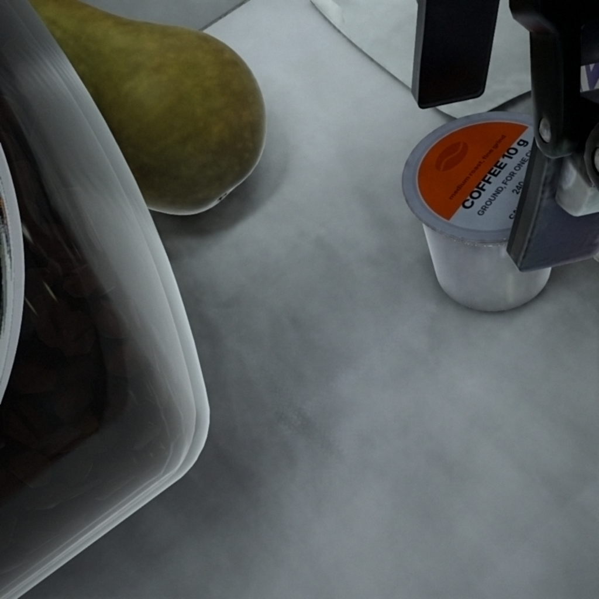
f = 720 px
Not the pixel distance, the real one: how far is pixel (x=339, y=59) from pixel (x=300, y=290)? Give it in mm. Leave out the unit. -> 125
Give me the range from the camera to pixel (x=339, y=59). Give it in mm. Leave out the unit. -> 323
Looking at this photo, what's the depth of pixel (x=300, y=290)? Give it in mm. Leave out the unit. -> 255
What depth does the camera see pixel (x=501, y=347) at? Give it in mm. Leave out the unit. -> 225
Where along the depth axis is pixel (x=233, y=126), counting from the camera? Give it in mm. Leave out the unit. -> 250
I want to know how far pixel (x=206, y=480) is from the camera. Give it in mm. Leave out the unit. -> 222
